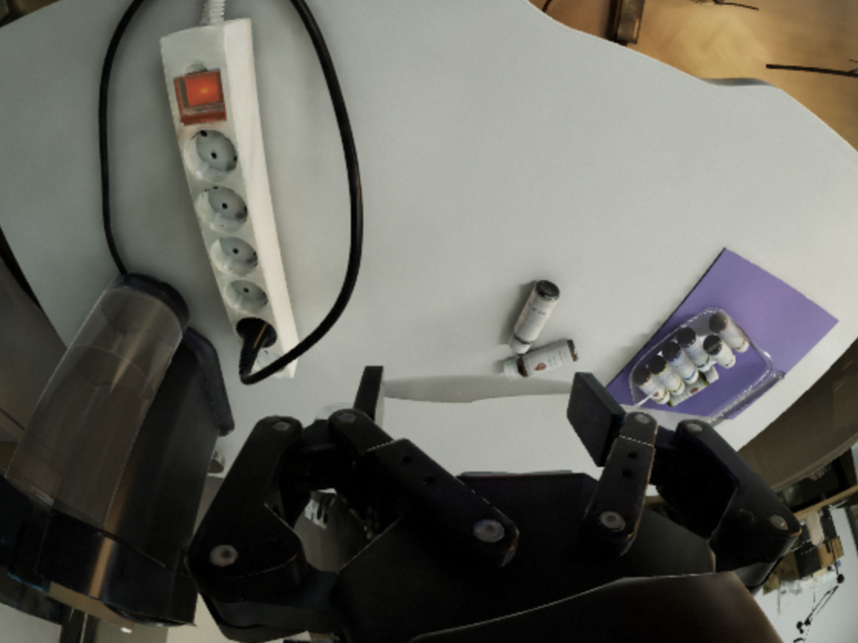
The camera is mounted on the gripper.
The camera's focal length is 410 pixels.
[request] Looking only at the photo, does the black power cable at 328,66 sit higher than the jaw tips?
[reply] yes
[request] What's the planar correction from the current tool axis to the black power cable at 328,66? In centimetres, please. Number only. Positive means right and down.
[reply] [-7.7, -15.7]
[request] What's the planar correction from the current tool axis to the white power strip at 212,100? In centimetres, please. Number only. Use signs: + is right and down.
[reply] [-14.8, -14.3]
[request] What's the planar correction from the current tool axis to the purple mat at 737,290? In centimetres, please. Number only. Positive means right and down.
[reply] [31.8, -0.7]
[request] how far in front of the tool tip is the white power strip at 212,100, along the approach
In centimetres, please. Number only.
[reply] 7.9
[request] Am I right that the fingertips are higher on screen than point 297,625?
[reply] yes
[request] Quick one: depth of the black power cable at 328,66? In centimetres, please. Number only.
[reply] 19.7
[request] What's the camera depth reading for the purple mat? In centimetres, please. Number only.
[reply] 34.6
